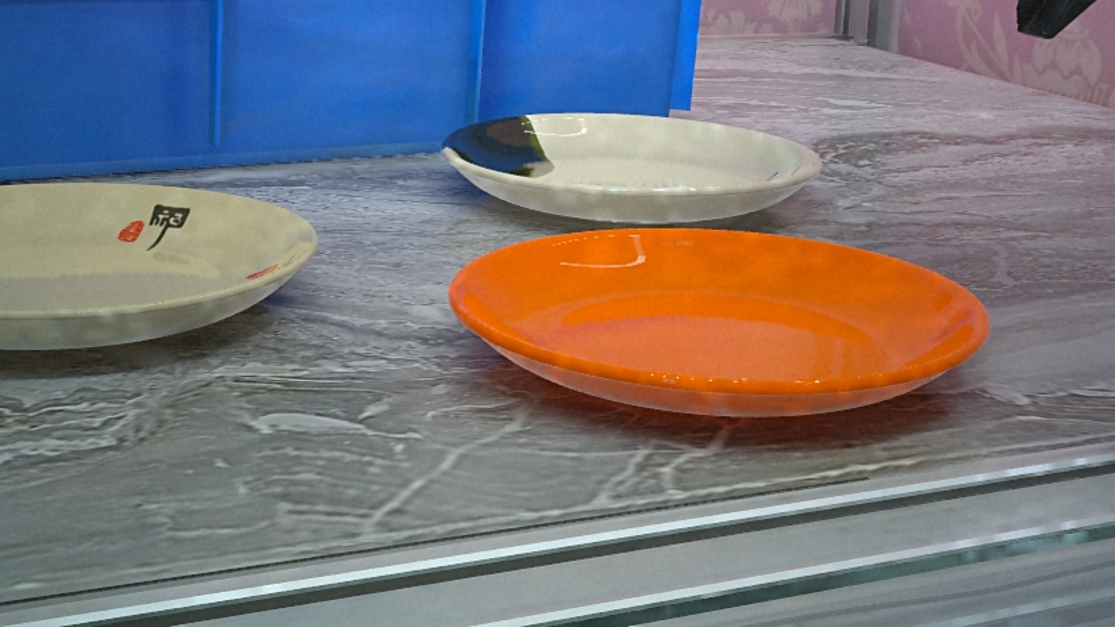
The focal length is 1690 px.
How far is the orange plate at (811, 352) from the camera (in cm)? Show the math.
Real size ≈ 14.3 cm
Edge pixels: (448, 302), (985, 343)
Apparent size = √((985 − 448)² + (343 − 302)²) = 539 px
Distance = focal length × real size / apparent size = 1690 × 14.3 / 539 = 44.8 cm
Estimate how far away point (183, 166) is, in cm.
69.5
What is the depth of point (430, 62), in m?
0.739
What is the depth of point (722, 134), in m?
0.732
